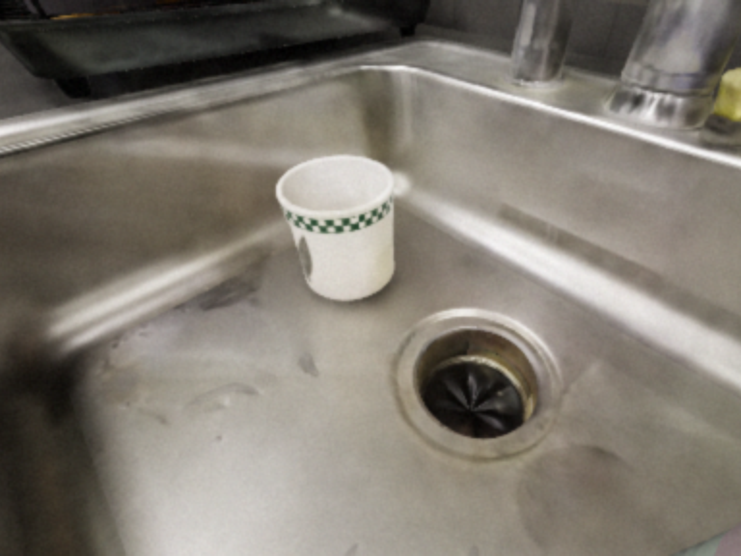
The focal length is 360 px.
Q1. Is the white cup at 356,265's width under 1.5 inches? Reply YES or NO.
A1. NO

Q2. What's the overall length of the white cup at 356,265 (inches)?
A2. around 4.4 inches

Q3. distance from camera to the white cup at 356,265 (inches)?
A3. around 10.3 inches

